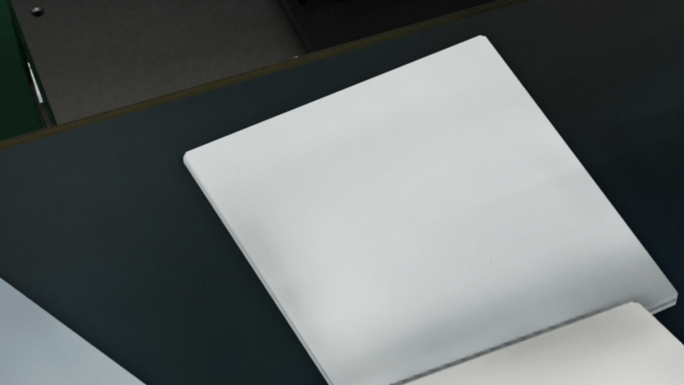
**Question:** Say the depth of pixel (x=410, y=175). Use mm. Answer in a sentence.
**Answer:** The image puts pixel (x=410, y=175) at a depth of 392 mm.

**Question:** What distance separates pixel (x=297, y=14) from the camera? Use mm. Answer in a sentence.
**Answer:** The depth of pixel (x=297, y=14) is 984 mm.

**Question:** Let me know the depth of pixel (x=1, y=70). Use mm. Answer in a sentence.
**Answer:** The distance between the lens and pixel (x=1, y=70) is 1480 mm.

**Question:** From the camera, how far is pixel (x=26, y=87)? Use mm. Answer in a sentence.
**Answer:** Pixel (x=26, y=87) is at a depth of 1464 mm.

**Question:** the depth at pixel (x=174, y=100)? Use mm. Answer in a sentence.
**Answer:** The scene depth at pixel (x=174, y=100) is 420 mm.

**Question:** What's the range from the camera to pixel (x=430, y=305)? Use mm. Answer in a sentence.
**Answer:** In this image, the depth of pixel (x=430, y=305) is roughly 363 mm.

